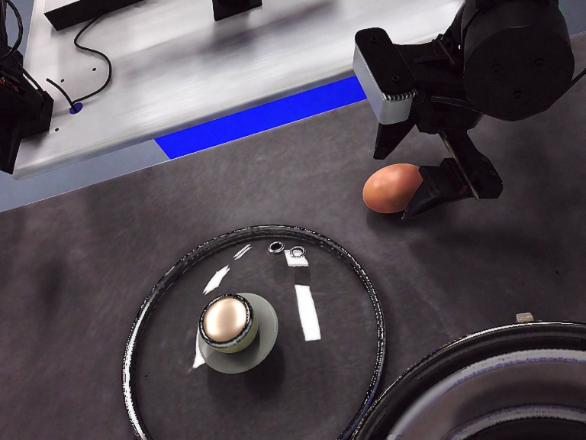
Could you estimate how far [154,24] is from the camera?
0.819m

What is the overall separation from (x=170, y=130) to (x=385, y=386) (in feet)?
1.324

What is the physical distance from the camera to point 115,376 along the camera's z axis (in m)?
0.549

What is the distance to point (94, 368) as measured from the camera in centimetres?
56.0

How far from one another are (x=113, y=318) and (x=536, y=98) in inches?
16.77

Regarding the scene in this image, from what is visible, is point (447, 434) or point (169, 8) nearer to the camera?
point (447, 434)

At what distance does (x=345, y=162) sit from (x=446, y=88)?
188 millimetres

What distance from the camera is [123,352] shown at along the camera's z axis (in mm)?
560

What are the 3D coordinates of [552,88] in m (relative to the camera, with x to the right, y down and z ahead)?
(0.154, -0.078, 0.357)

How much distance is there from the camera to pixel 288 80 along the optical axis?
0.690m

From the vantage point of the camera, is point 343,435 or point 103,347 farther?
point 103,347

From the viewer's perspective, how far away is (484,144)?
571mm

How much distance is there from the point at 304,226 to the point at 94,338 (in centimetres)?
23.0

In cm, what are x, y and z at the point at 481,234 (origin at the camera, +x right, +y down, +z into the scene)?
(16.3, 1.3, 52.1)

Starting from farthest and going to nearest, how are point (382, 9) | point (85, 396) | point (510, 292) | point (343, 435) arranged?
point (382, 9) > point (85, 396) > point (510, 292) > point (343, 435)

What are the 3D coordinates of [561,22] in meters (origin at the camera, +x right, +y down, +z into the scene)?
(0.157, -0.115, 0.351)

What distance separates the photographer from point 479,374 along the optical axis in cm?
33.9

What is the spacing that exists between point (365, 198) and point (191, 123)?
26.8cm

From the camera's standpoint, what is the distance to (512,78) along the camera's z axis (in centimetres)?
35.7

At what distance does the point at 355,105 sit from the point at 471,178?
9.25 inches

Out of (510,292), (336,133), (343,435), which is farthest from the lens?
(336,133)

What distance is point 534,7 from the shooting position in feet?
1.148
